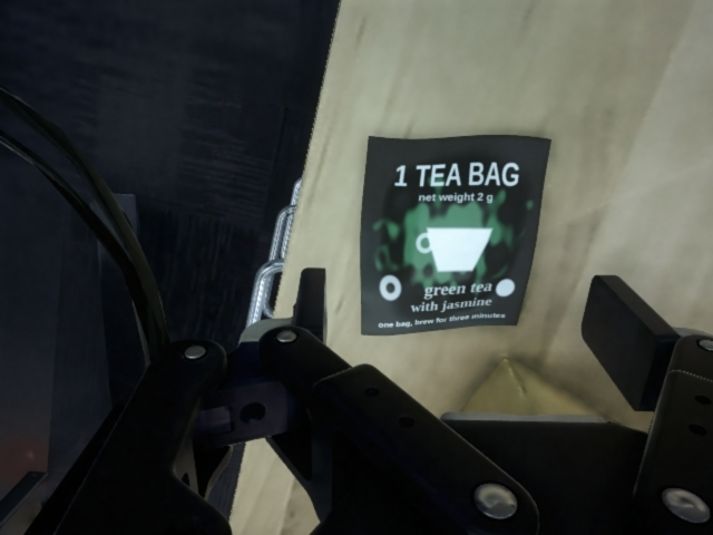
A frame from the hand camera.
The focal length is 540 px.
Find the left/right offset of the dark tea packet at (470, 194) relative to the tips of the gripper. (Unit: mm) 10 to the right
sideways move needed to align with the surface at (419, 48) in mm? 9 to the left
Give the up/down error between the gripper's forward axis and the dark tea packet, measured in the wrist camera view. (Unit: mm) 21 up
